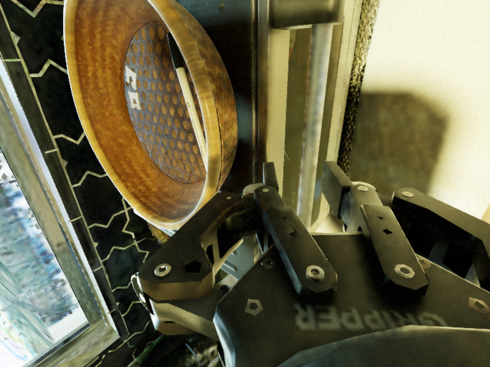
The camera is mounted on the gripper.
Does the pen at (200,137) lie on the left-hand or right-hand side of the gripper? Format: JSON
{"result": "left"}
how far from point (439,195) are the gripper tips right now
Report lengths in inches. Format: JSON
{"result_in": 12.8}
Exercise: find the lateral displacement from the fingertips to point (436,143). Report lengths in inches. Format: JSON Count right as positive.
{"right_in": 9.0}
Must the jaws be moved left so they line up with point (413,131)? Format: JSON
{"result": false}
